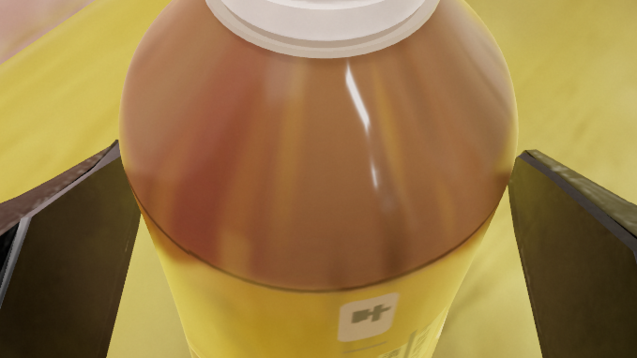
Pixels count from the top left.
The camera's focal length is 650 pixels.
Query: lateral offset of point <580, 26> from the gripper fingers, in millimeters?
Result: right 123 mm
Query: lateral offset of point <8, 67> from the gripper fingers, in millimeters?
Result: left 145 mm
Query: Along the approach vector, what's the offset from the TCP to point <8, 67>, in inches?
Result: approx. 4.3 in
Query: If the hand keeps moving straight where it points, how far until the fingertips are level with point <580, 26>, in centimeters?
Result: approx. 14.4 cm
